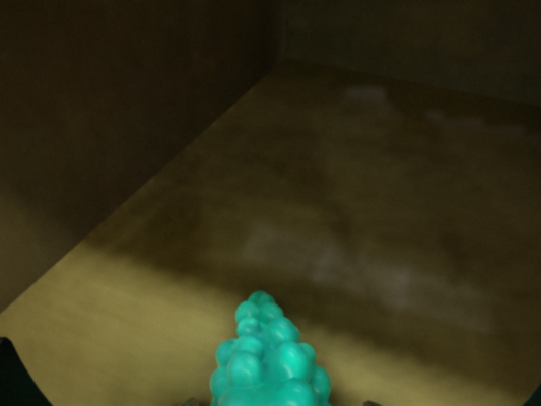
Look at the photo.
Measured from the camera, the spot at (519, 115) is 33 centimetres away.
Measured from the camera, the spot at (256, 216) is 24 centimetres away.
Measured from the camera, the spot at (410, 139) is 30 centimetres away.
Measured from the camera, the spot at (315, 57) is 40 centimetres away.
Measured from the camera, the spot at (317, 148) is 29 centimetres away.
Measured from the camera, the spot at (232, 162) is 28 centimetres away.
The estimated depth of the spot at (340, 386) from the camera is 16 centimetres.
